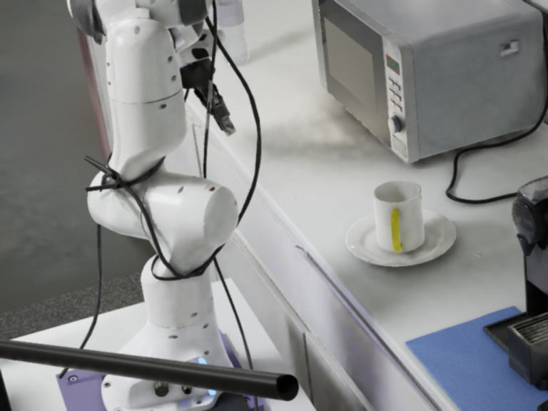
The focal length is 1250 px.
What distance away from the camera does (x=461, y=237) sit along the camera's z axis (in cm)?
215.4

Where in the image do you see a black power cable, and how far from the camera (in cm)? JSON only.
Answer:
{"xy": [449, 195], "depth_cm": 225.2}

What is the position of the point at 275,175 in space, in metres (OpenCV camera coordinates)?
(0.002, -0.059, 2.427)

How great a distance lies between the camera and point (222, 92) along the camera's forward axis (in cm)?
279.2

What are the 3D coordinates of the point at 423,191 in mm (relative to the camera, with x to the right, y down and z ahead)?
(275, -26, 2306)

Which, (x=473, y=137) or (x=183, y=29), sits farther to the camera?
(x=473, y=137)

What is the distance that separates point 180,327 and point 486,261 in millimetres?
521

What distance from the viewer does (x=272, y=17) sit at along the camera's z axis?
3153 mm

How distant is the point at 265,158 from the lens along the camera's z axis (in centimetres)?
249.4

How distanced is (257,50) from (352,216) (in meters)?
0.840

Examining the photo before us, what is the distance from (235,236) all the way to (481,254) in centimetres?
79.6

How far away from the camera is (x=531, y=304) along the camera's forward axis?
75.33 inches

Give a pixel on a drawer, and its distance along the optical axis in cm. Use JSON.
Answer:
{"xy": [360, 354], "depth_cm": 210.7}

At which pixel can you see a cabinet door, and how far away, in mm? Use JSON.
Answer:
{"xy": [326, 387], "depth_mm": 2373}

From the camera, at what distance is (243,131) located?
102.70 inches

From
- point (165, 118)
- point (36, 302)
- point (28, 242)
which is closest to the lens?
point (165, 118)

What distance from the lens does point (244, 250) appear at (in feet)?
8.863

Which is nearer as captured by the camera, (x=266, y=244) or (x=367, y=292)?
(x=367, y=292)

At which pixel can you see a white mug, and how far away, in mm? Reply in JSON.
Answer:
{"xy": [399, 214], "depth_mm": 2080}

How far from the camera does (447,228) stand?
2.150 meters

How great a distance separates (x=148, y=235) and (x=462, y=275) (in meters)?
0.522
